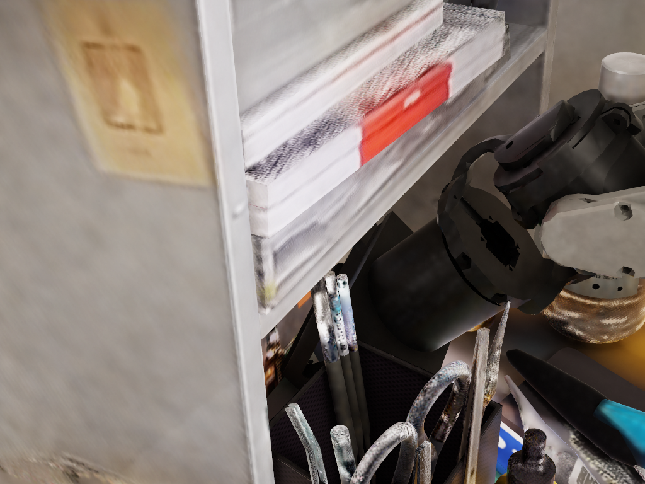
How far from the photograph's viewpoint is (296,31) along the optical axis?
13.25 inches

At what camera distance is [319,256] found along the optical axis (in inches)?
14.61

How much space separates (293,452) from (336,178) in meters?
0.143

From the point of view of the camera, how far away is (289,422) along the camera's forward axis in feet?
1.379

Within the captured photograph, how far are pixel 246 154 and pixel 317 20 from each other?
0.207 feet

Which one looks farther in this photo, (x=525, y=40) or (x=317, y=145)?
(x=525, y=40)

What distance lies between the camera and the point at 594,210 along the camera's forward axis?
0.382 m

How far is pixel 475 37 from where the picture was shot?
42.7cm

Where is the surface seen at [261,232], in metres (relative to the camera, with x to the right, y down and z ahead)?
(-0.021, -0.003, 0.325)

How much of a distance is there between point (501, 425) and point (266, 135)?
26.1 cm

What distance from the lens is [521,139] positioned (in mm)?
420

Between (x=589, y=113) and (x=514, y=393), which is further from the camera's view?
(x=514, y=393)

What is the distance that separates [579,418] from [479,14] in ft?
0.704

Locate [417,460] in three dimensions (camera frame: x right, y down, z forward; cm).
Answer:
(3.4, 7.8, 33.5)

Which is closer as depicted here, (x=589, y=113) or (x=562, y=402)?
(x=589, y=113)

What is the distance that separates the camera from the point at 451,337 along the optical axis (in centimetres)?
47.9

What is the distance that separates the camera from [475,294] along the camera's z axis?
44.8cm

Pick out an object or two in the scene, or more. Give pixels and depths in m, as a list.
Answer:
- white box [360,155]: 0.365 m
- mottled silver rod [339,441]: 0.345 m
